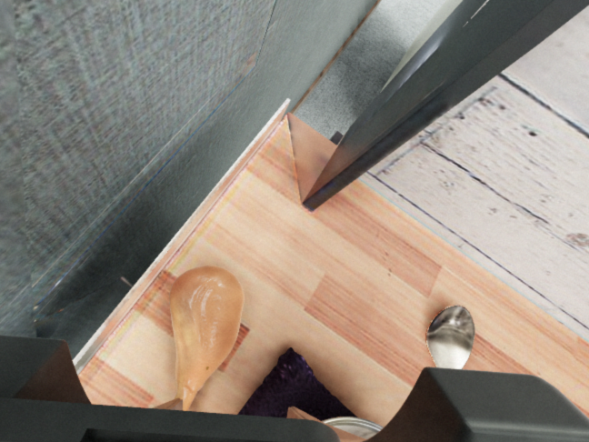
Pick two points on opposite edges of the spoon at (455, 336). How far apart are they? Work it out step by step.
True size ≈ 3.5 cm
Edge pixels: (425, 336), (474, 336)
Apparent size = 474 - 425 = 49 px
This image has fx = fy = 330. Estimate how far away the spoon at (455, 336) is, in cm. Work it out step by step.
Distance = focal length × true size / apparent size = 330 × 3.5 / 49 = 23.6 cm
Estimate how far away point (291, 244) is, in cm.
23.3
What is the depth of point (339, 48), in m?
0.988
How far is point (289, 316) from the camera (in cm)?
21.8
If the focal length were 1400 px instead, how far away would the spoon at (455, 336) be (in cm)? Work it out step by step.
Distance = focal length × true size / apparent size = 1400 × 3.5 / 49 = 100.0 cm
